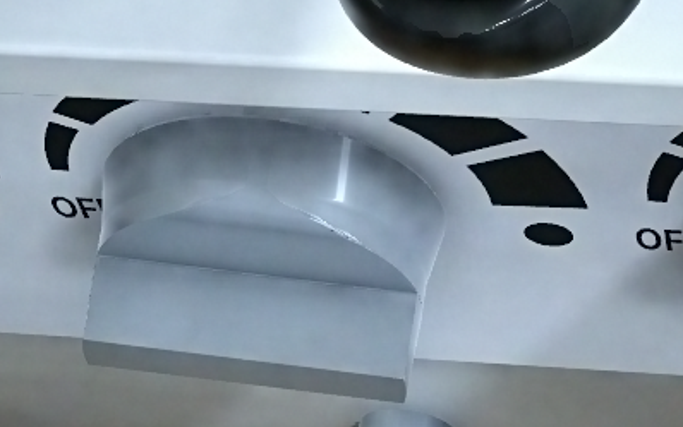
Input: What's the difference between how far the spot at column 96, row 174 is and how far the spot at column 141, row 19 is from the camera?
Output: 0.055 meters.
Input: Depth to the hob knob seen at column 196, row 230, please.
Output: 0.378 meters.
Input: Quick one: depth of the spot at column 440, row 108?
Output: 0.339 meters.
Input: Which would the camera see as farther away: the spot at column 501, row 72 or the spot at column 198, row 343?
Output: The spot at column 198, row 343.
